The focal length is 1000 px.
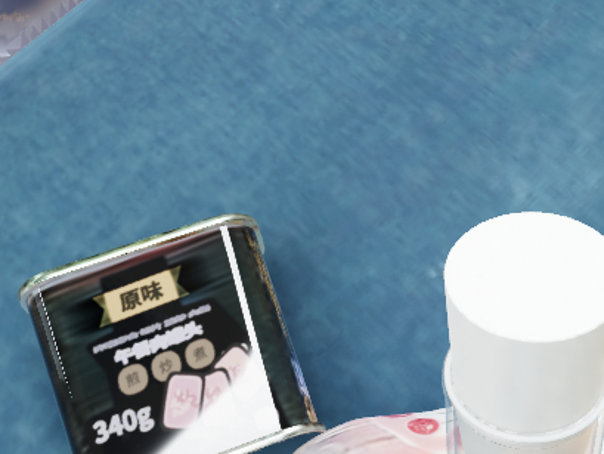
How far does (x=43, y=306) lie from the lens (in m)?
0.403

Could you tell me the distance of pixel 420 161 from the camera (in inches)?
18.53

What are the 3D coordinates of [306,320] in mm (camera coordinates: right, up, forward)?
(2, -41, 443)

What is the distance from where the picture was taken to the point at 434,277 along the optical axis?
446 mm

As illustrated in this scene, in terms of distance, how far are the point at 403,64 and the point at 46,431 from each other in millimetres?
233

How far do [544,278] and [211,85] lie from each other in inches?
15.89

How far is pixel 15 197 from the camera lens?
47.9cm

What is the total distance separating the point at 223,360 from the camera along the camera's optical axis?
1.274 feet

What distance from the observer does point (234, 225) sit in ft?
1.348

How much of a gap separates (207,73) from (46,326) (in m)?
0.157

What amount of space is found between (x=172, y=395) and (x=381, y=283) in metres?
0.111

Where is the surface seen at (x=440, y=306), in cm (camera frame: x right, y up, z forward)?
(6.1, -3.5, 44.0)

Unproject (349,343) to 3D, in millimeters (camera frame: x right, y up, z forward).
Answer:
(21, -51, 437)

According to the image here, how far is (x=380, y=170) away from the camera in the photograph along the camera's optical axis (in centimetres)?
47.0

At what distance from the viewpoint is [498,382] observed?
10.6 centimetres

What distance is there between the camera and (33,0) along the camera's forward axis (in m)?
0.703
